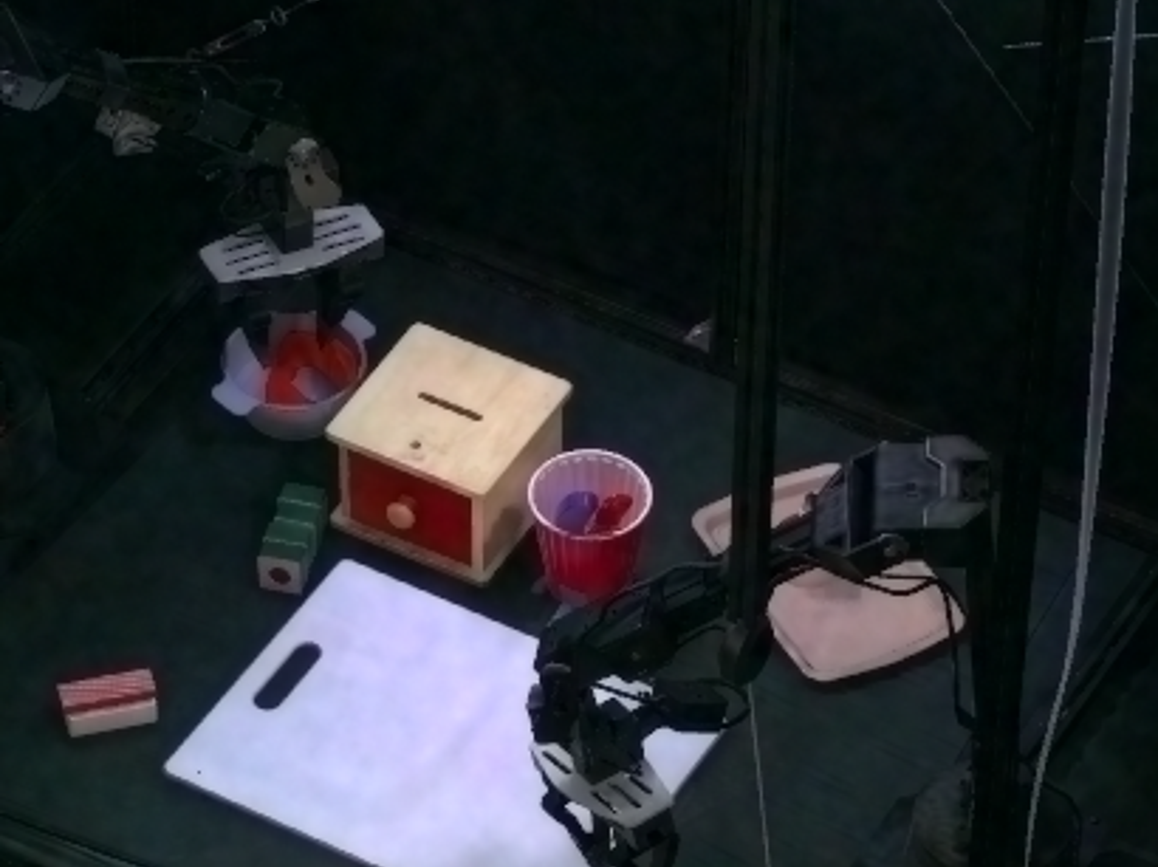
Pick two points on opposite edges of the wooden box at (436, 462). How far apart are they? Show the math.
Actual size: about 18.2 cm
Endpoints: (400, 553), (483, 347)
Size in pixels = sqrt((483 - 400)^2 + (553 - 347)^2) = 222 px
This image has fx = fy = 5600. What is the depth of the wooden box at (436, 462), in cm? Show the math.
Depth = focal length * actual size / size in pixels = 5600 * 18.2 / 222 = 459.1 cm
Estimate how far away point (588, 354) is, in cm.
477.7
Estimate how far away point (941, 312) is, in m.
4.615
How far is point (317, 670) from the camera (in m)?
4.507
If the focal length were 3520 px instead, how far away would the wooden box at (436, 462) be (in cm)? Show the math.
Depth = focal length * actual size / size in pixels = 3520 * 18.2 / 222 = 288.6 cm
